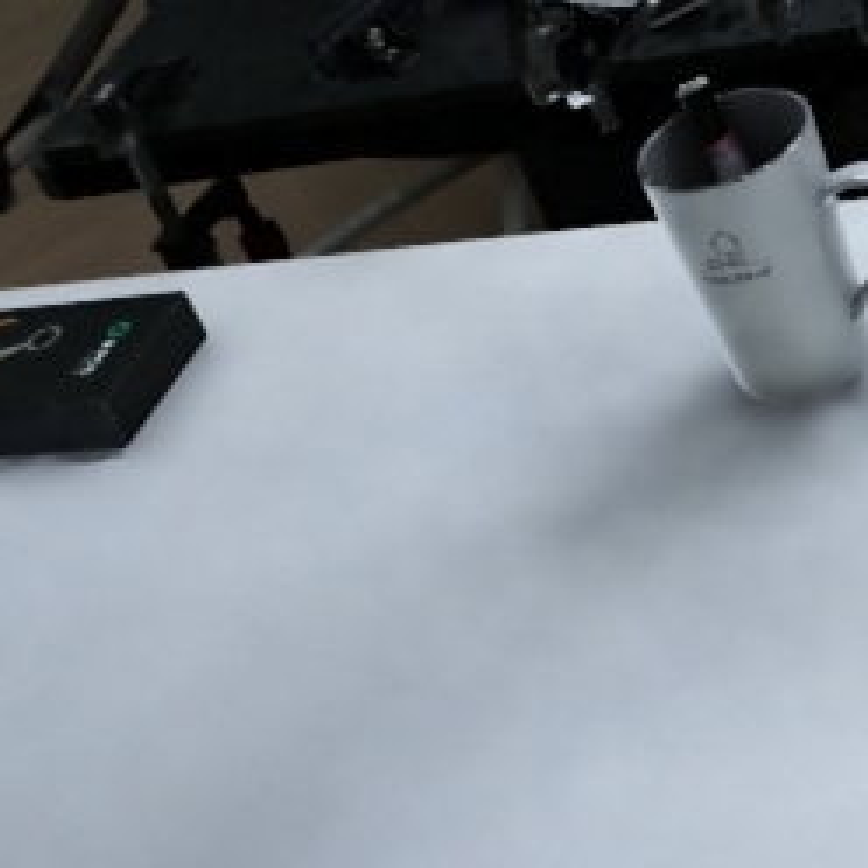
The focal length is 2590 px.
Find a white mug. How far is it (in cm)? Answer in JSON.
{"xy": [771, 281], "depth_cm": 117.5}
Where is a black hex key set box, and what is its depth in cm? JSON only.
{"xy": [99, 376], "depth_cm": 138.0}
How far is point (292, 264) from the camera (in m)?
1.489
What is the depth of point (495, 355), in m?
1.334
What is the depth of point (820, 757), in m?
1.004
